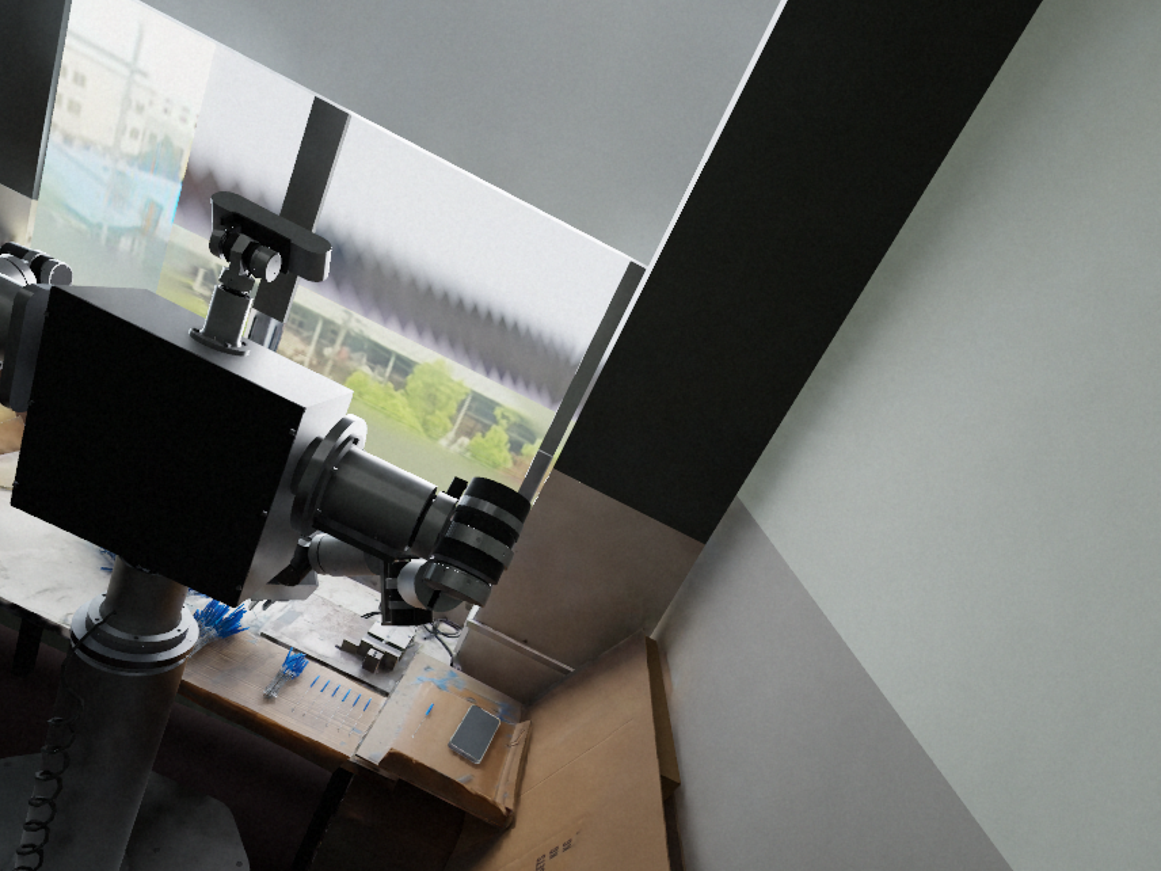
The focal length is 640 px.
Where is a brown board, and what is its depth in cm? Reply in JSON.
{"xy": [238, 668], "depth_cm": 129.4}
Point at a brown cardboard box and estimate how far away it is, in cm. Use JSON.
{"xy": [570, 773], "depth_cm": 123.5}
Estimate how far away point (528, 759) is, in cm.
140.6
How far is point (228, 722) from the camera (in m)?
2.10
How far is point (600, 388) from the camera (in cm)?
145.6
